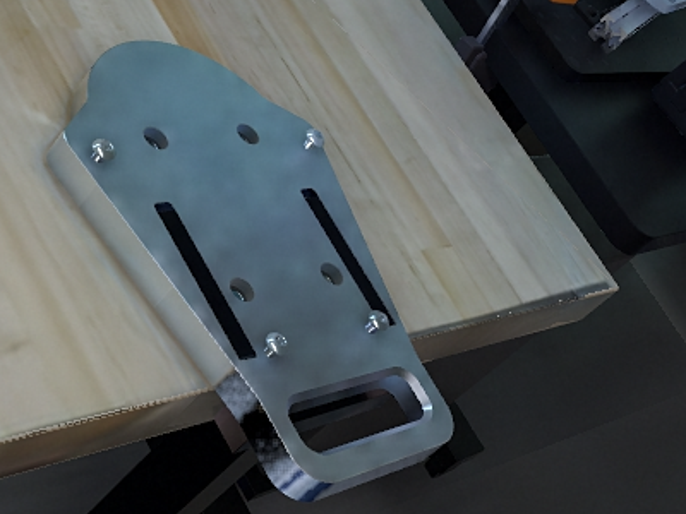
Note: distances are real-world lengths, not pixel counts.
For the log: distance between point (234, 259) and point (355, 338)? 3.1 inches
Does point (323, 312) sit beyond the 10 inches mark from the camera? yes
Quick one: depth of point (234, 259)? 26.5 inches
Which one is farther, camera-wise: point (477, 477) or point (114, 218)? point (477, 477)
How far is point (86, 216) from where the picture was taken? 25.8 inches
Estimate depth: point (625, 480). 83.7 inches
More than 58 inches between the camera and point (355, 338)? no
